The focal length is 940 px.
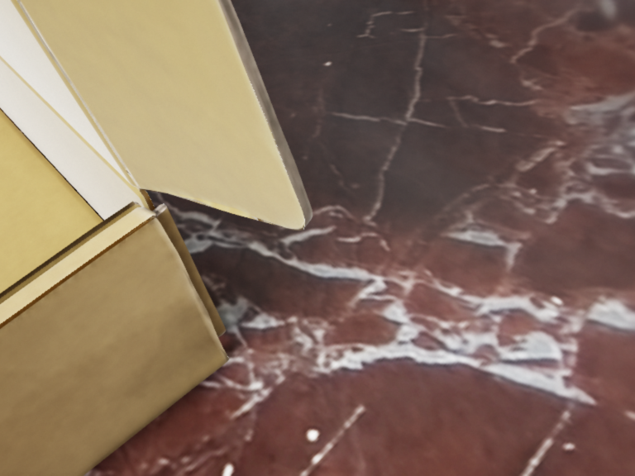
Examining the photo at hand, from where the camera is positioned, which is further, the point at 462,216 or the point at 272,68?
the point at 272,68

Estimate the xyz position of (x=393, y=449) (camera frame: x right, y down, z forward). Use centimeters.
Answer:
(1.5, 4.2, 18.7)

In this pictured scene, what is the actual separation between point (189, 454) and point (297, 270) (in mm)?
49

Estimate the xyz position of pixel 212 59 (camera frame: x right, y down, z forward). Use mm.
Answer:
(-12, -20, 108)

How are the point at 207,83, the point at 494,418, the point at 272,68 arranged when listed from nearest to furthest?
the point at 207,83 → the point at 494,418 → the point at 272,68

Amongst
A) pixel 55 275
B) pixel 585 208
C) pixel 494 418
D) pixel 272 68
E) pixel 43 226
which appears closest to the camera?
pixel 55 275

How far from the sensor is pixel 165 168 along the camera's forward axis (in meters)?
0.15

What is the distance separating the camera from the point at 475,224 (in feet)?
0.71

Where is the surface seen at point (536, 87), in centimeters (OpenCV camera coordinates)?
(5.5, -3.8, 23.7)

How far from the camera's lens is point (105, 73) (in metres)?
0.13

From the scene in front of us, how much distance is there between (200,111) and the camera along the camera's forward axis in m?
0.12

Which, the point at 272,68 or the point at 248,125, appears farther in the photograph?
the point at 272,68

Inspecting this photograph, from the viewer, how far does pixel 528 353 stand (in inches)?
7.64

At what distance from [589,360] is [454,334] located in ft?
0.09

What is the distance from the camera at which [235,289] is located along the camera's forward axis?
216mm

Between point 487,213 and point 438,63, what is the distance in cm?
5.2

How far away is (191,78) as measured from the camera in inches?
4.60

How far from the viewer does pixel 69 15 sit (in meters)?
0.12

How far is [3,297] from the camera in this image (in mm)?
159

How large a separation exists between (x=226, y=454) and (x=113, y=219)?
5.7 centimetres

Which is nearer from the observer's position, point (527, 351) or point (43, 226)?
point (527, 351)

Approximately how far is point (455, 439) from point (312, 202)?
70 mm
